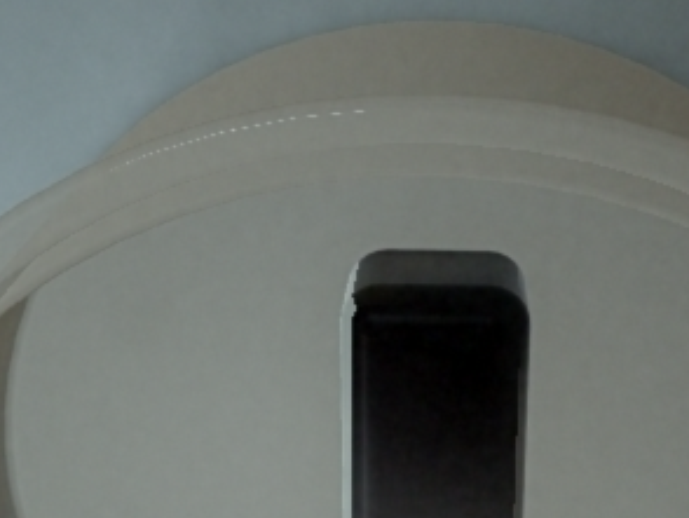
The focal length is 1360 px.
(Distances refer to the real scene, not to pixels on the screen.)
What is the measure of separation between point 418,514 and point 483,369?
1.7 centimetres

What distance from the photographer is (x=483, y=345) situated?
12.5 centimetres

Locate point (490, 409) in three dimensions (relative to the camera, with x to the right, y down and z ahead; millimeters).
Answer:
(14, 14, 127)

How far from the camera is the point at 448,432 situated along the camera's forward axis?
5.04 inches

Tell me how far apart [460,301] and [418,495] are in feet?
0.065

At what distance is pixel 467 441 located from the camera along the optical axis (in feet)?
0.420

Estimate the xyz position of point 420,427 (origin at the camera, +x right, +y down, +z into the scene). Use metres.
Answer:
(0.007, 0.016, 0.128)

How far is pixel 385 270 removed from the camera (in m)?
0.131

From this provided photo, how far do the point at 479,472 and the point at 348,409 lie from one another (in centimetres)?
1.4

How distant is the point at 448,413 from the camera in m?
0.127

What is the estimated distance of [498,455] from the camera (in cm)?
12.8

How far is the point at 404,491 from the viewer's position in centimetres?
13.0

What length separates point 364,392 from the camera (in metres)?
0.128

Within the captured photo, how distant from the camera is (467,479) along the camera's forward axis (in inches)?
5.09

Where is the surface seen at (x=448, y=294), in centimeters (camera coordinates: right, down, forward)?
(1.0, 0.3, 12.6)

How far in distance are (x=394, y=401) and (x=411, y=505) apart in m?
0.011
